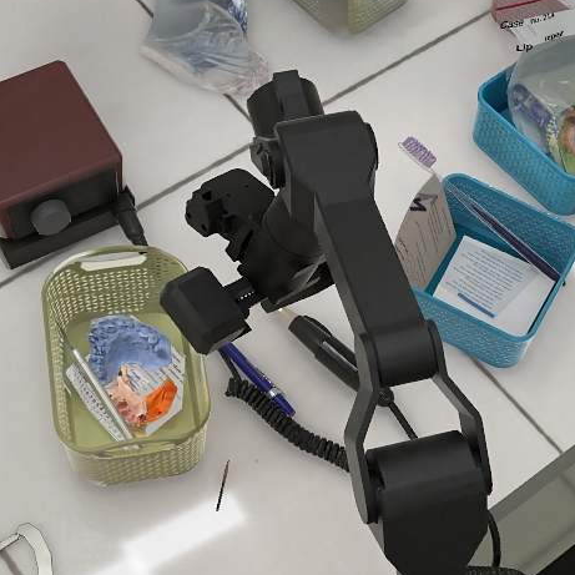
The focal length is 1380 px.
depth at the blue pen at (261, 381):
1.25 m.
d(the blue pen at (261, 381), the dark red control box at (16, 171)):
0.29 m.
depth at the dark red control box at (16, 171):
1.26 m.
3D dist the black coiled cord at (301, 437) to the surface at (543, 186):
0.36 m.
camera depth of the black coiled cord at (301, 437):
1.22 m.
the surface at (373, 338) depth from viewpoint:
0.85 m.
more remote of the surface at (157, 372) and the surface at (283, 257):
The surface at (157, 372).
foreground pick, the surface at (543, 186) vs the surface at (257, 142):
The surface at (257, 142).
